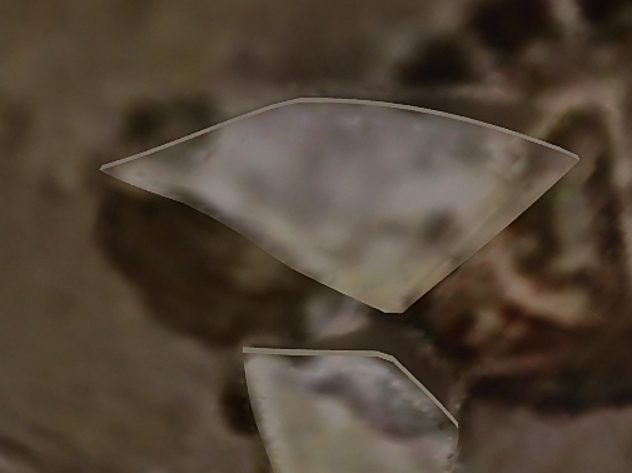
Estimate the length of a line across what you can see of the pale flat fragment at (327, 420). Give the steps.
Actual span ≈ 3.4 cm
Endpoints: (254, 418), (457, 424)
Span in the image = √((457 − 254)² + (424 − 418)²) = 203 px
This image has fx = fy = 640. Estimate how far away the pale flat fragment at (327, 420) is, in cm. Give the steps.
Distance from the camera = focal length × actual span ÷ span in the image = 640 × 3.4 ÷ 203 = 10.7 cm
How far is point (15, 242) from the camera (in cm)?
8.4
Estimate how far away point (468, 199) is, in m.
0.080
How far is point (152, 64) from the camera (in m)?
0.070
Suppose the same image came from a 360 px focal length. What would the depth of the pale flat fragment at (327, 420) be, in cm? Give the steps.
Distance from the camera = focal length × actual span ÷ span in the image = 360 × 3.4 ÷ 203 = 6.0 cm
